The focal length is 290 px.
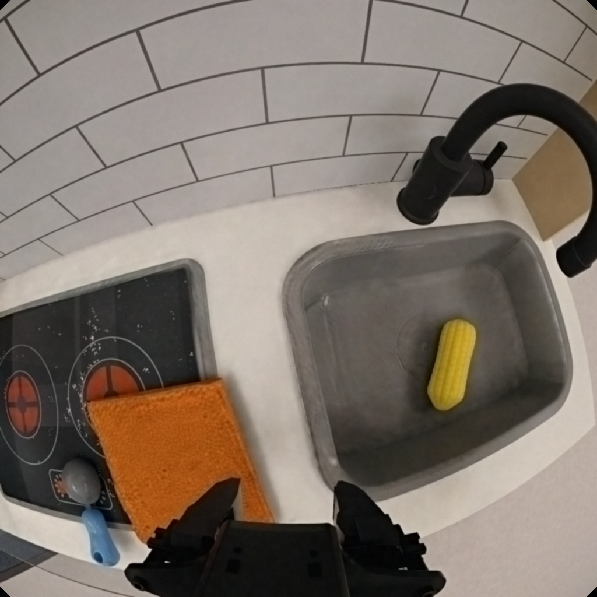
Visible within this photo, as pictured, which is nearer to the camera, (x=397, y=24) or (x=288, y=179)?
(x=397, y=24)

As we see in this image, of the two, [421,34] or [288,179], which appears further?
[288,179]

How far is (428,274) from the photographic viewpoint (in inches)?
9.98

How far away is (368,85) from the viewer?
0.12 m

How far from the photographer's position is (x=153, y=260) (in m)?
0.19

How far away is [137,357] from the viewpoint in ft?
0.55

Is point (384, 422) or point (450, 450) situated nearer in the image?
point (450, 450)

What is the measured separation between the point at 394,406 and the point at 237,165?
224 mm

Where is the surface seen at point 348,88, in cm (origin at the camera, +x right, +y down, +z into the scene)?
(2.6, -11.1, 12.1)

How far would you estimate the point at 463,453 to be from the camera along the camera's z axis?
153mm

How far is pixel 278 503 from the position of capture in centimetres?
14.9

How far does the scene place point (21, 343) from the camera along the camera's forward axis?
0.544 ft

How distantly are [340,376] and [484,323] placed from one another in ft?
0.52

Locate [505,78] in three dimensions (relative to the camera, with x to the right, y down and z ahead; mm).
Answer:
(130, -138, 107)

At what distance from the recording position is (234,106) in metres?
0.12

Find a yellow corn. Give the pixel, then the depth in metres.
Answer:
(455,367), 0.205 metres

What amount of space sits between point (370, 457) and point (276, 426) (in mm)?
90

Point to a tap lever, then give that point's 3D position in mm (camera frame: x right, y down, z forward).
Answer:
(487,179), at (136, -85, 162)

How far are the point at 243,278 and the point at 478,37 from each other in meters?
0.21
